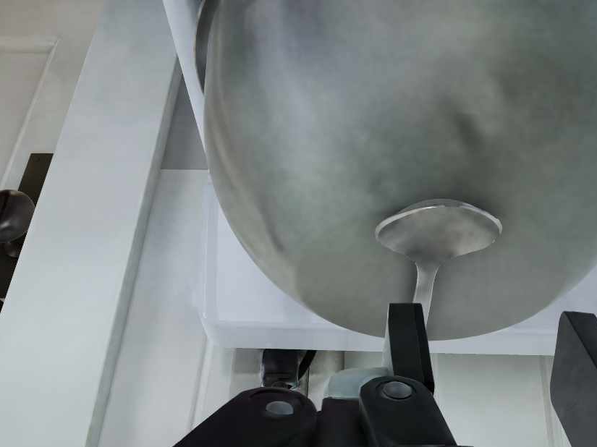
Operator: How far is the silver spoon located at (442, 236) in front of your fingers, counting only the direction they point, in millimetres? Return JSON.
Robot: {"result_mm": 111}
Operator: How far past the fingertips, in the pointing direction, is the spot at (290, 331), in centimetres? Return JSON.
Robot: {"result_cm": 29.6}
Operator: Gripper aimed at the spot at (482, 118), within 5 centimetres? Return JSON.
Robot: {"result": true}
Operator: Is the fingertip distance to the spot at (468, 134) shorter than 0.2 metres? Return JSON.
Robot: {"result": true}
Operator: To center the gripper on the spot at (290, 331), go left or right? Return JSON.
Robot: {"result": "left"}
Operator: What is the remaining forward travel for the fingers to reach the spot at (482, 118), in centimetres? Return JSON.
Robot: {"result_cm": 10.5}
